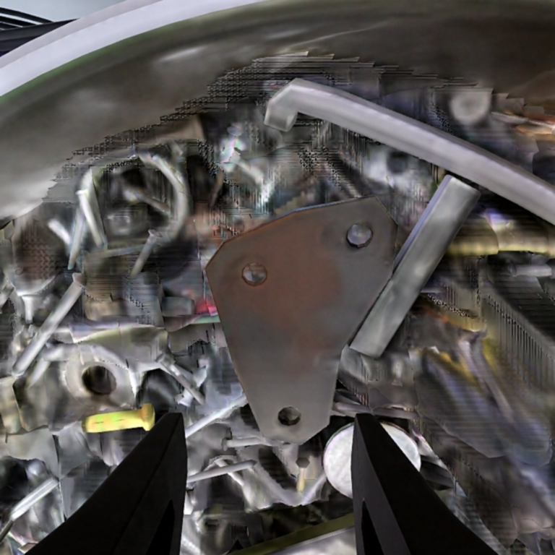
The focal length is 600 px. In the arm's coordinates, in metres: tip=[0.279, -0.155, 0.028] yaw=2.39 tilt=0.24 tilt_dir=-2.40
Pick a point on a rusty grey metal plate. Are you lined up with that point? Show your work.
Rusty grey metal plate: pixel (295, 358)
Spot straight below the gripper: (269, 421)
Offset right in the picture ≈ 0.005 m
Offset up in the picture ≈ 0.013 m
Picture right, in the arm's axes = (cos(yaw), sin(yaw)) = (cos(2.39), sin(2.39)) = (-0.731, 0.683)
Picture up, in the arm's axes = (-sin(yaw), cos(yaw)) = (-0.683, -0.731)
Move = offset right × picture right + offset up × picture up = 0.005 × (-0.731, 0.683) + 0.013 × (-0.683, -0.731) = (-0.013, -0.006) m
Target = tip + move = (0.279, -0.155) + (-0.013, -0.006) = (0.266, -0.161) m
Distance to move = √((-0.013)² + (-0.006)²) = 0.014 m
Lined up (within 0.02 m)? 0.014 < 0.02, so yes
